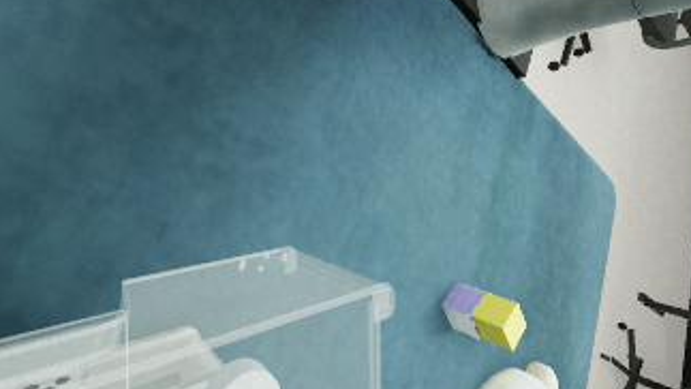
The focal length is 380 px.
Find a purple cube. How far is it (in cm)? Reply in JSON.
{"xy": [454, 302], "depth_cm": 42.9}
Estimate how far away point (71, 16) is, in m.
0.23
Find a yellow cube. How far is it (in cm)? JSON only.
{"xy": [499, 328], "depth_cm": 38.1}
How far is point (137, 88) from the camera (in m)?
0.25
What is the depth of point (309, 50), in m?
0.33
